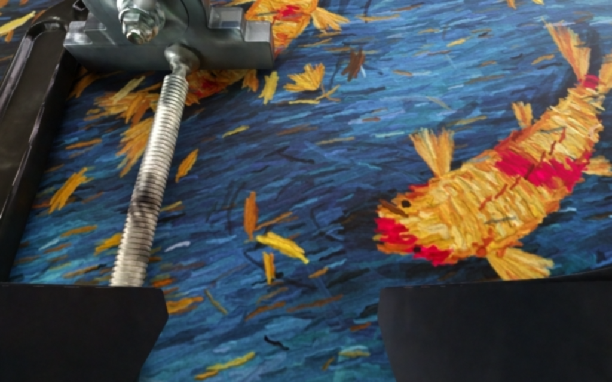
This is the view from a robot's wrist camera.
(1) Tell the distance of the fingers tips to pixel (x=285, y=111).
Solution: 16.1 cm
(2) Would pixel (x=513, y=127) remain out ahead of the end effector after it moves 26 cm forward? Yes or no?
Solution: no
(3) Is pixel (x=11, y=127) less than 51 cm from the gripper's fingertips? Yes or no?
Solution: yes
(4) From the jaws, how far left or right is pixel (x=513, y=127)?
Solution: 16.2 cm to the right
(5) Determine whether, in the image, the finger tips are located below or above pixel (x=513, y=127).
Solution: below
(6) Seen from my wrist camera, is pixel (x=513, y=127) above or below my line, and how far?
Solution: 2.4 cm up
